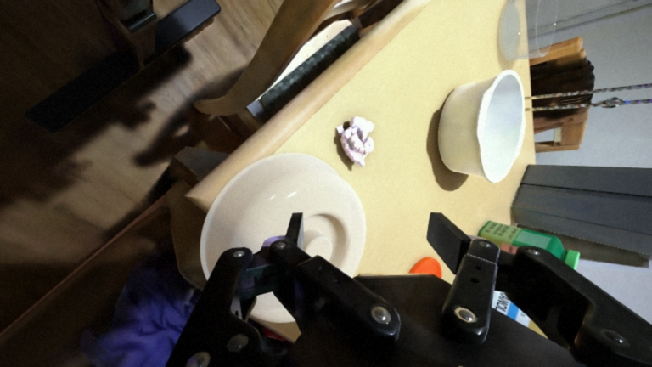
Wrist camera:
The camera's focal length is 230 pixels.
Question: how far r the fingers from the crumpled paper at (360, 146)
Give it in inches. A rough figure will do. Just the number.
Answer: 6

Question: With 20 inches more along my pointing direction, would I still be short of the white bowl at (472, 125)? Return a boolean.
Answer: false

Question: how far ahead along the gripper direction is the point at (373, 170)
Give it in inches. A rough figure will do. Just the number.
Answer: 8

Question: I need to line up with the white bowl at (472, 125). How far sideways, in inches? A rough figure will do.
Answer: right by 9

Question: Tell me whether the jaws would still fall short of the point at (457, 151) once pushed 5.7 inches along their axis. Return a boolean.
Answer: true

Question: State whether the point at (373, 170) appears left or right of the gripper.
Answer: right

Question: How far is the white bowl at (472, 125) displaced vertically from the end effector's aim, in the end effector frame, in inches? A rough figure will do.
Answer: up by 2

